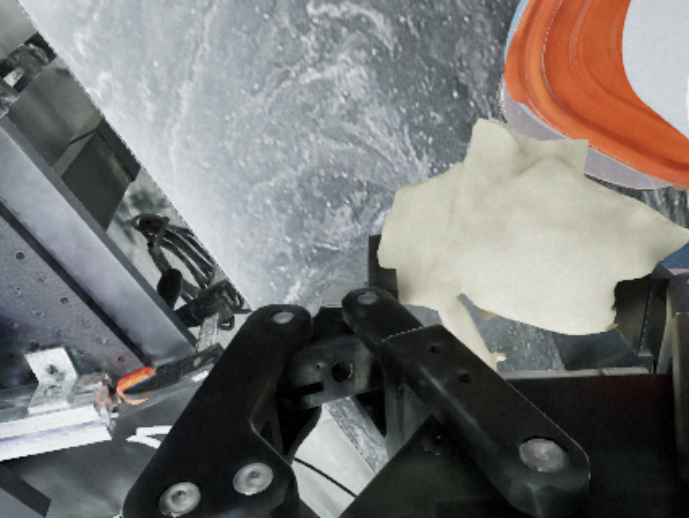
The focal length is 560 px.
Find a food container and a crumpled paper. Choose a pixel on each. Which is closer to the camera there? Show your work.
Food container: at (613, 175), depth ≈ 29.6 cm
Crumpled paper: at (519, 198), depth ≈ 13.2 cm
Depths: 13.2 < 29.6
Answer: crumpled paper
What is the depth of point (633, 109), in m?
0.271
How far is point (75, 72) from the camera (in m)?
0.271
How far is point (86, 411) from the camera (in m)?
0.478
